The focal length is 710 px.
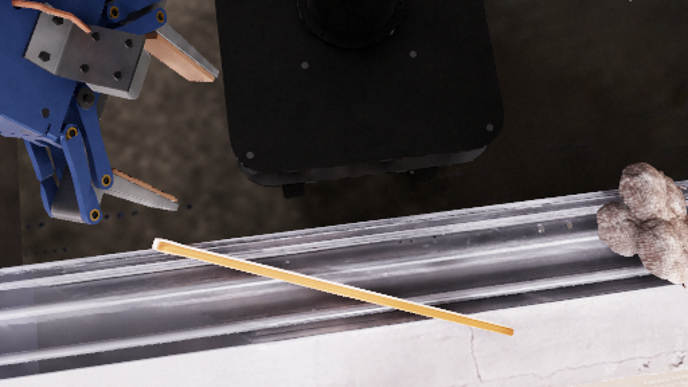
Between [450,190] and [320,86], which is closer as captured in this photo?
[320,86]

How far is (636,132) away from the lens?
166.7 cm

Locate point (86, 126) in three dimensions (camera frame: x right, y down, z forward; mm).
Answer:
(-125, -32, 345)

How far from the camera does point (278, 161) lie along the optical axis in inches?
47.62

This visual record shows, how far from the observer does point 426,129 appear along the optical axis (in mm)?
1238

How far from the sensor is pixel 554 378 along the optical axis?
1.753 ft

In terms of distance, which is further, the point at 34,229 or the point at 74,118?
the point at 34,229

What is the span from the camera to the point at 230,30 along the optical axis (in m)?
1.256

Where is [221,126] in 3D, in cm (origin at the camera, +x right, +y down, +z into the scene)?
(-28.0, -15.1, 160.8)

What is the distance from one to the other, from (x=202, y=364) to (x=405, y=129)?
2.598 ft

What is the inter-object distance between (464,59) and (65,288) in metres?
0.919

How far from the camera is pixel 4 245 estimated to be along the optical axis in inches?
59.98

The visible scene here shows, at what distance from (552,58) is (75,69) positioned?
1534 millimetres

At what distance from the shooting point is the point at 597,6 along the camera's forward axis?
1.732 metres

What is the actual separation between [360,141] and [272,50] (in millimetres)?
228

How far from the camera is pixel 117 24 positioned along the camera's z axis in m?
0.360

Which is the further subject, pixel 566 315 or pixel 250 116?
pixel 250 116
